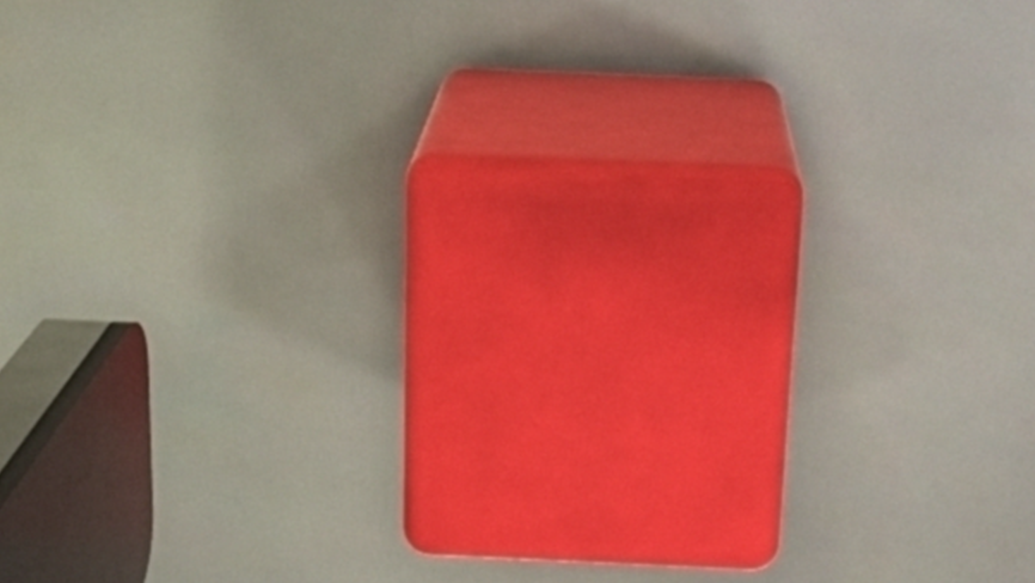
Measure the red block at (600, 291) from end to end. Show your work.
Actual span: about 5.0 cm
Edges: (588, 562), (610, 74)
Apparent span = sqrt((610 - 588)^2 + (562 - 74)^2) = 488 px
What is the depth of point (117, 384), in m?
0.15
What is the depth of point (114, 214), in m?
0.22
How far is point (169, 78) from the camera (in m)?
0.22
